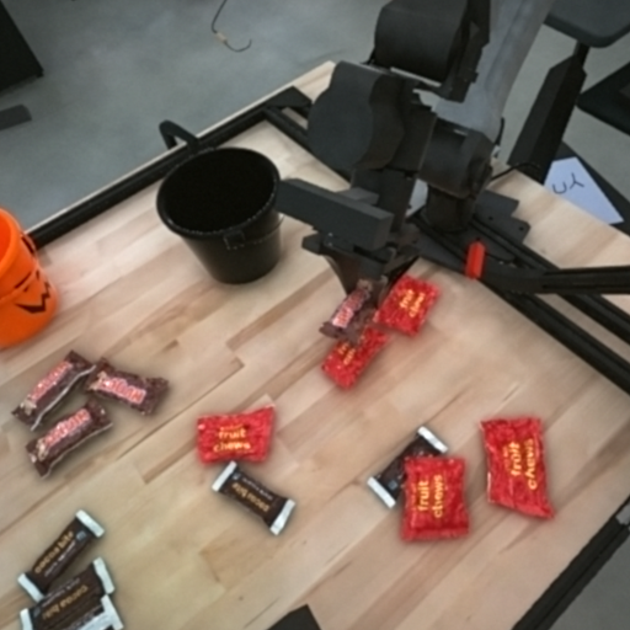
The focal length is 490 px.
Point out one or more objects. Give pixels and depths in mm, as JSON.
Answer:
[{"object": "black bucket", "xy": [218, 198], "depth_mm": 659}, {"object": "brown candy bar", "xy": [356, 316], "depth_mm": 512}, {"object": "orange pumpkin bucket", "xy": [9, 287], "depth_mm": 565}, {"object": "red candy bag", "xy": [524, 459], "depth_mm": 465}]

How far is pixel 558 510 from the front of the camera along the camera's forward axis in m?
0.45

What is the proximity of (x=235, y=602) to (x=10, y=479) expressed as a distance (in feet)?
0.93

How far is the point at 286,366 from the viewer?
56.7 cm

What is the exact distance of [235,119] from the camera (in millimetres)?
799

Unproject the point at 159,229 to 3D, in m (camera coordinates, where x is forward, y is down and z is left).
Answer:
(0.713, -0.123, 0.224)

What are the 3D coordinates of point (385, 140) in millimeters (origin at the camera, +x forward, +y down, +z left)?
(354, -126, -52)

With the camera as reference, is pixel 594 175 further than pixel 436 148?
Yes

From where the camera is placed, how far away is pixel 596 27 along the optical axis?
2.174 ft

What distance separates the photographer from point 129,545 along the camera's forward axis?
1.582 feet

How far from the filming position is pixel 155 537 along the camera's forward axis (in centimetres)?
48.3

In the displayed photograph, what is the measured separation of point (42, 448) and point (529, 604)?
498 mm

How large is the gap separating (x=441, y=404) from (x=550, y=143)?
1.862 feet

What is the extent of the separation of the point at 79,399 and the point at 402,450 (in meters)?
0.38

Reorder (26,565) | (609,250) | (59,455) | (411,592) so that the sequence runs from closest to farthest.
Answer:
(411,592) < (26,565) < (59,455) < (609,250)

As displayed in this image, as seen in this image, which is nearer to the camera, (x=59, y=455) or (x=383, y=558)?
(x=383, y=558)

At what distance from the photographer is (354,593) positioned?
43.5cm

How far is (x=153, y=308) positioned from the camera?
25.07 inches
